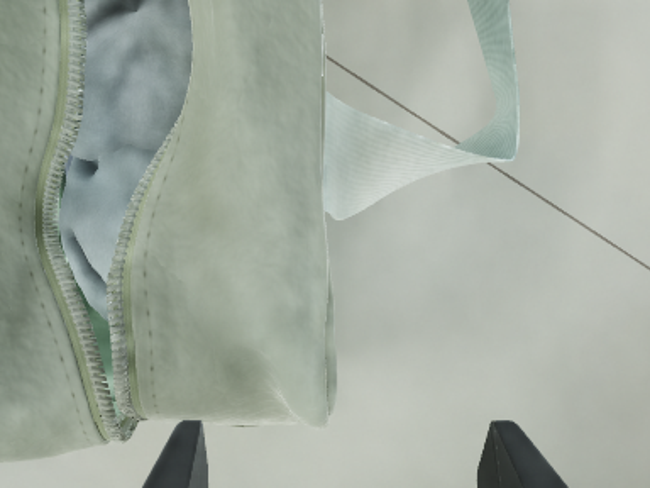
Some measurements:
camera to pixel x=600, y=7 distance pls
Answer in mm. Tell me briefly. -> I'd estimate 305 mm.
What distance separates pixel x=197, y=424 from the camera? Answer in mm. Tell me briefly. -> It's about 101 mm away.
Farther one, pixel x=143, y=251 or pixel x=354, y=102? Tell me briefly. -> Farther: pixel x=354, y=102
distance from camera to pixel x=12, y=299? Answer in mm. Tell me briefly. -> Estimated at 150 mm.
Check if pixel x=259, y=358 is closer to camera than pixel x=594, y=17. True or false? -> true
